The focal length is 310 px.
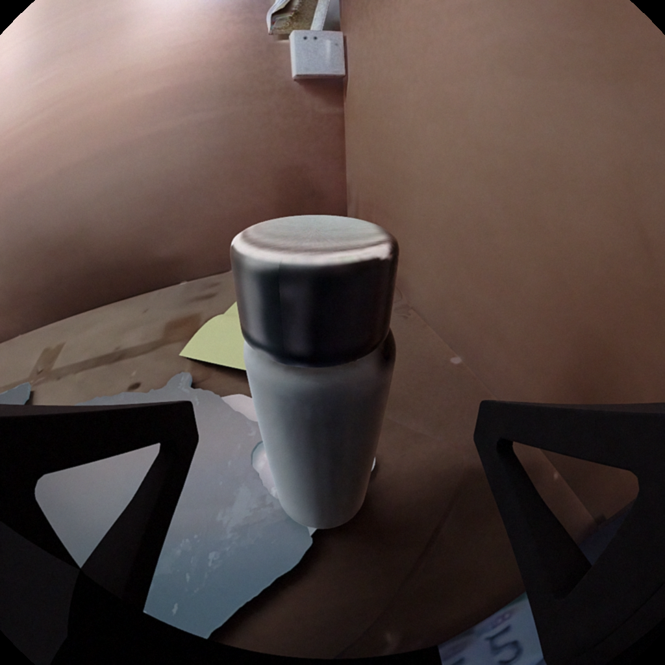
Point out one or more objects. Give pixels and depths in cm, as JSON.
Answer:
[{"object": "white wall socket", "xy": [313, 54], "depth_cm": 35.1}]

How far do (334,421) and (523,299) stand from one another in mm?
204

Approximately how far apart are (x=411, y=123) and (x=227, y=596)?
473 mm

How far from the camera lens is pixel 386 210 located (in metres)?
0.42

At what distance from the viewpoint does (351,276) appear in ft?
0.27

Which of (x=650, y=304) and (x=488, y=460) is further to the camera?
(x=650, y=304)

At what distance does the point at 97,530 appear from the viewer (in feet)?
0.53

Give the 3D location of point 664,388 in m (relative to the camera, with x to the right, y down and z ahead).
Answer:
(0.203, 0.034, 0.106)

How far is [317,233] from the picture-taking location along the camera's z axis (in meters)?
0.10

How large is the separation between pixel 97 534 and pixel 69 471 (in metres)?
0.08

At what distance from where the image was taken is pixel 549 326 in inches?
7.93

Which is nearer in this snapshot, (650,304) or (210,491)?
(650,304)

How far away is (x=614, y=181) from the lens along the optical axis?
11.5 centimetres

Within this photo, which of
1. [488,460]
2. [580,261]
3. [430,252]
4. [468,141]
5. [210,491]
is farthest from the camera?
[430,252]

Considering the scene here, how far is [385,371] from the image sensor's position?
0.11 meters

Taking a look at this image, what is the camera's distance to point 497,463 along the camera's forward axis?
71 mm

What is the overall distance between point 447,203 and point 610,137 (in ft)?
0.63

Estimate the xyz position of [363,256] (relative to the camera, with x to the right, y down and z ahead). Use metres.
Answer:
(0.009, -0.022, 0.085)
